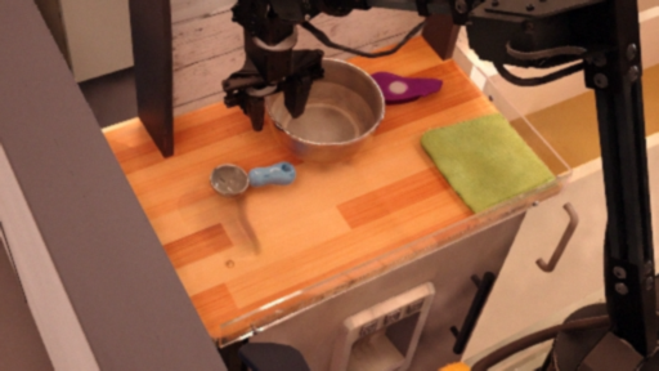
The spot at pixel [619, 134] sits 531 mm from the camera.
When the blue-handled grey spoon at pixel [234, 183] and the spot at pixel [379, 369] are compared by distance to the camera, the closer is the blue-handled grey spoon at pixel [234, 183].
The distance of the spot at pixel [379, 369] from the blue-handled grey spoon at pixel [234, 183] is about 331 mm.
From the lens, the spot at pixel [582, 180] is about 1018 mm away.
